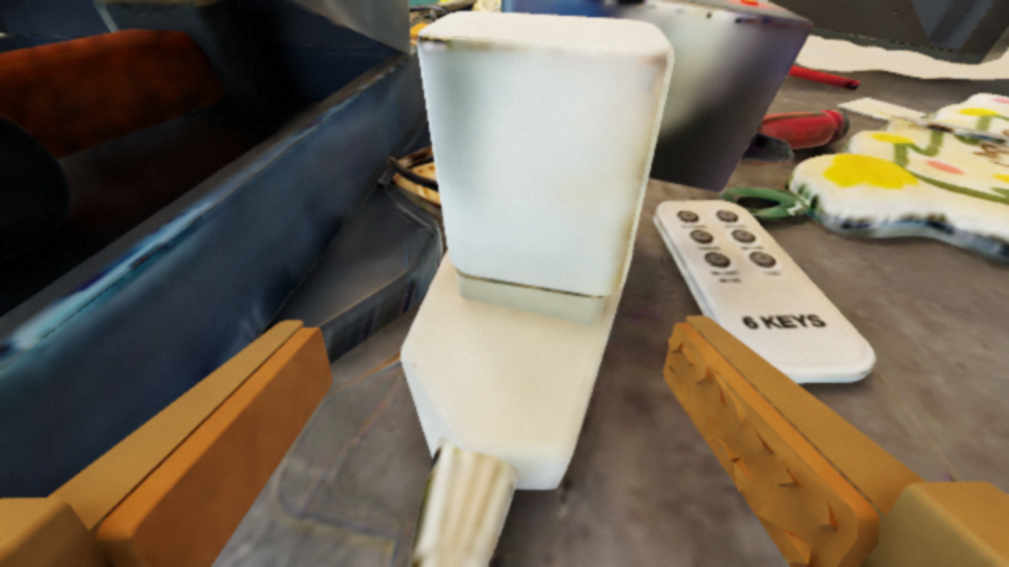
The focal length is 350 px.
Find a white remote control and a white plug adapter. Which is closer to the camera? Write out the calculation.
White remote control: pixel (798, 322), depth ≈ 10.0 cm
White plug adapter: pixel (519, 392), depth ≈ 6.8 cm
Comparison: 6.8 < 10.0
Closer to the camera: white plug adapter
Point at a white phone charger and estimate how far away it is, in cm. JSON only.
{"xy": [577, 95], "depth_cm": 4.7}
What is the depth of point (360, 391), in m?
0.092
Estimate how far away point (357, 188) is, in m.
0.124
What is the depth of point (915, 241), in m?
0.136
